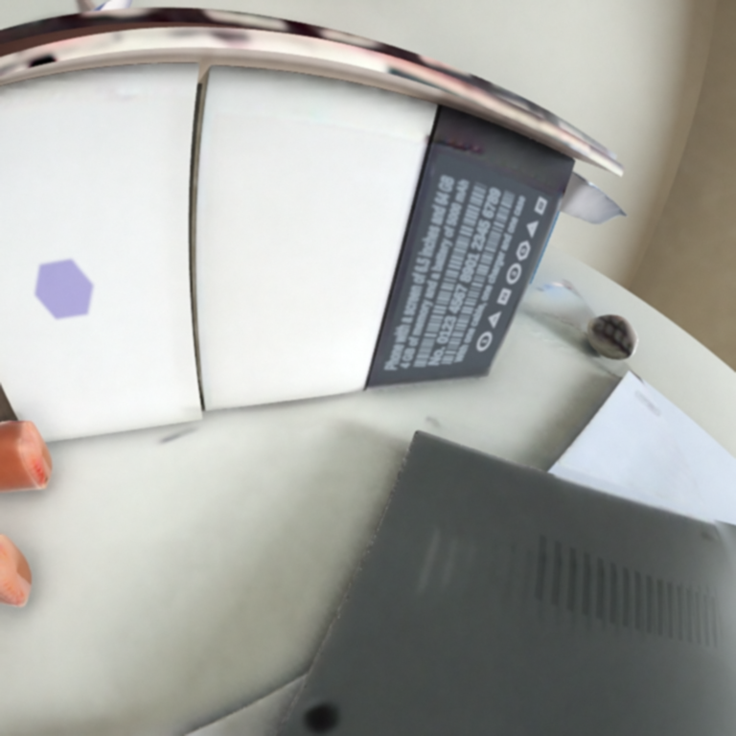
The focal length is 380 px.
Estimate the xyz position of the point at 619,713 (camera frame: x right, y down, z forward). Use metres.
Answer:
(0.058, 0.079, 0.046)

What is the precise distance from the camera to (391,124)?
3.00 inches

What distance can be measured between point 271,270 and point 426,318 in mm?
53

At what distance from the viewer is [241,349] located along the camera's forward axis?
100mm

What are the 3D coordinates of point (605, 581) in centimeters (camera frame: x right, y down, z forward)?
(6.3, 5.7, 7.6)

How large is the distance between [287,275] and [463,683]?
0.332 feet

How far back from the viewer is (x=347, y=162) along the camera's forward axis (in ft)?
0.259

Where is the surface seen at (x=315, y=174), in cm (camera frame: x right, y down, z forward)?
(-1.2, -4.4, 7.8)

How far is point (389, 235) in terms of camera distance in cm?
9.7

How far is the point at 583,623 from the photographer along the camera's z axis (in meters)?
0.067

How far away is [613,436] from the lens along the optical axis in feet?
0.428

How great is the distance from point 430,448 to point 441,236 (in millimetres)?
61

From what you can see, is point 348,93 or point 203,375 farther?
point 203,375

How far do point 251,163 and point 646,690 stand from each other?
0.156 m

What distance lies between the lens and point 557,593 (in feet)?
0.240

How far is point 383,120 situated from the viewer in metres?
0.075

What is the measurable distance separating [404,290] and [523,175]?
52 millimetres

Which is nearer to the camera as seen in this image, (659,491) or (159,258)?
(159,258)

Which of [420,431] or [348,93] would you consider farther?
[420,431]

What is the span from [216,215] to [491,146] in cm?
7.4

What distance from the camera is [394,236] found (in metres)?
0.097
